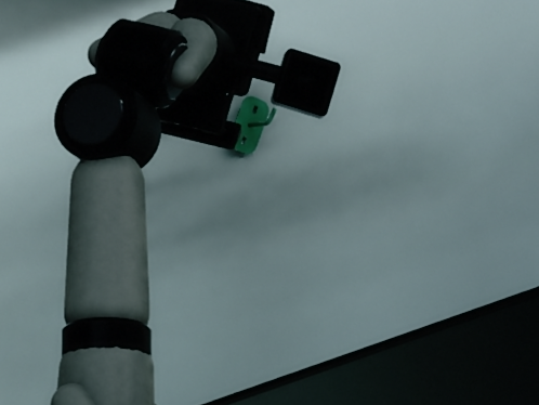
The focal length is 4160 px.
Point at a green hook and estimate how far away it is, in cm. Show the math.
Location: (251, 123)
Edge pixels: (237, 150), (262, 100)
Size in the image = √((262 - 237)² + (150 - 100)²) = 56 px
True size ≈ 4.4 cm
Distance = focal length · true size / size in the image = 4160 · 4.4 / 56 = 326.9 cm
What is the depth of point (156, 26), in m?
3.020
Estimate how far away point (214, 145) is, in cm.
312.9
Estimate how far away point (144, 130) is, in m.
2.979
